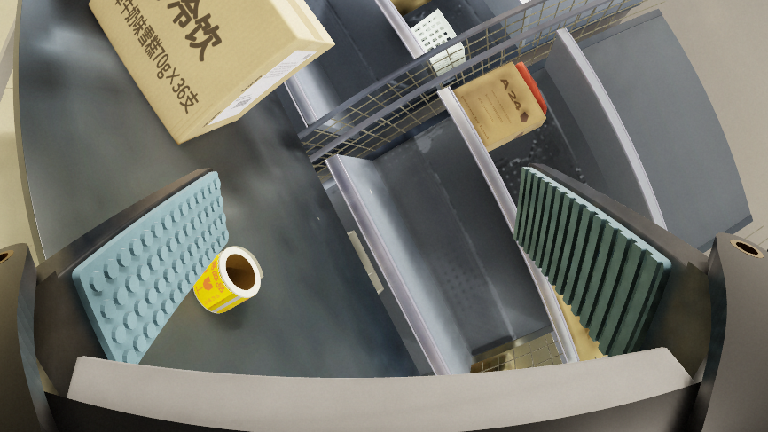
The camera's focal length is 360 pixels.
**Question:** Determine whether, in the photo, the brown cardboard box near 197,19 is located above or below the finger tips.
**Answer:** above

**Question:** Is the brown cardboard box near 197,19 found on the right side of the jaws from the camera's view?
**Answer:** no

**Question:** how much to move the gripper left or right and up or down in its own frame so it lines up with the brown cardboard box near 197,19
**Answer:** 8.2 in left and 5.3 in up

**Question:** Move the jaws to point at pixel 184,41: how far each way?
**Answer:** 9.0 in left and 4.4 in up

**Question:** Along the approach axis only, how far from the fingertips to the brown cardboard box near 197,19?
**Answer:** 12.5 in

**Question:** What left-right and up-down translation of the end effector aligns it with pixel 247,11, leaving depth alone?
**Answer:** 5.5 in left and 5.2 in up

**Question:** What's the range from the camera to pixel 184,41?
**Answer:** 13.6 in

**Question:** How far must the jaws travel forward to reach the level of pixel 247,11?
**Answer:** 12.2 in

